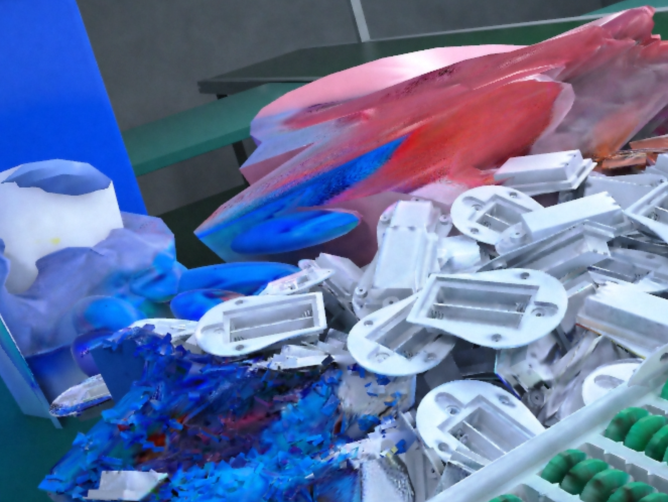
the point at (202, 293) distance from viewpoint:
69.3cm
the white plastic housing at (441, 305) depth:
47.4cm
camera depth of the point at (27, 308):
73.7cm
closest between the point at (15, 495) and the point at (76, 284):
the point at (15, 495)
